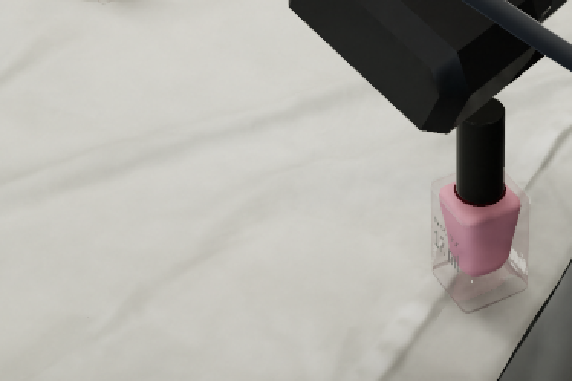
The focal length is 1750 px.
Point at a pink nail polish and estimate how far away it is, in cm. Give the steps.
Pixel: (477, 256)
Opposite edges: (431, 242), (528, 240)
Span in the image = √((528 - 431)² + (242 - 240)²) = 97 px
Actual span ≈ 3.6 cm
Depth = focal length · actual span / span in the image = 1750 · 3.6 / 97 = 64.9 cm
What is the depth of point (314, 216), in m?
0.672
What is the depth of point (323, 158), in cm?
69.5
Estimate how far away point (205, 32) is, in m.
0.774
